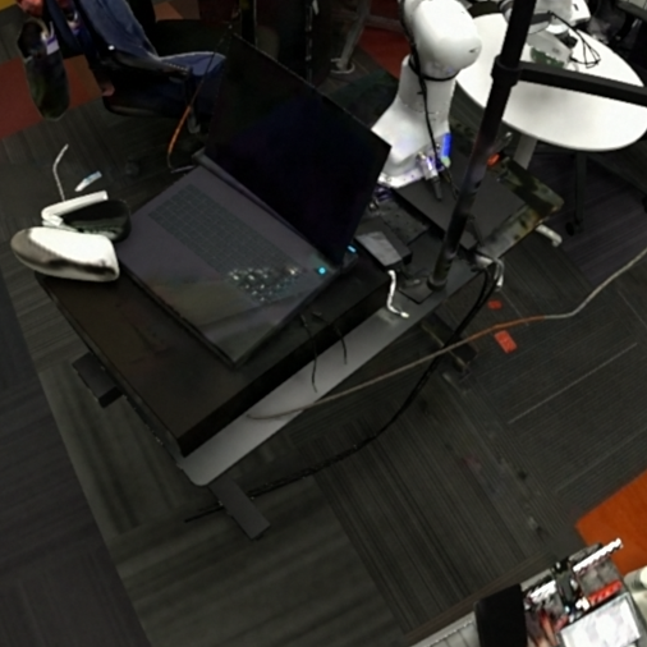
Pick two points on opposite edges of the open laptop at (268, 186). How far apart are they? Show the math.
True span ≈ 45.1 cm
Opposite edges: (179, 320), (328, 97)
Span in the image = √((328 − 179)² + (320 − 97)²) = 268 px
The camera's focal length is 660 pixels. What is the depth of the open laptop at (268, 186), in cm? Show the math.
Distance from the camera = focal length × true span / span in the image = 660 × 45.1 / 268 = 111.1 cm
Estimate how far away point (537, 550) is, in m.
1.686
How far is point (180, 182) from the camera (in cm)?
124.3
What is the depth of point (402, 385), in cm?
195.2
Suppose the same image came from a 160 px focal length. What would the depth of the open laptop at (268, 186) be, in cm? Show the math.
Distance from the camera = focal length × true span / span in the image = 160 × 45.1 / 268 = 26.9 cm
